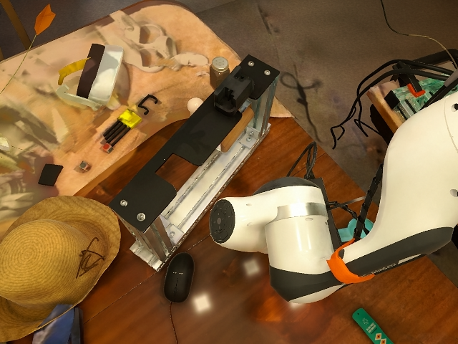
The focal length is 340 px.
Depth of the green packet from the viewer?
Approx. 74.2 cm.
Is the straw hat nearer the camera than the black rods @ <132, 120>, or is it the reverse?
The straw hat.
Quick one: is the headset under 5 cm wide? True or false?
False.
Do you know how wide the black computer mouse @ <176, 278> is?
Approx. 6.0 cm.
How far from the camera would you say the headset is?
Approx. 92.5 cm.
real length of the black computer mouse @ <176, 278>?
Approx. 10.9 cm.
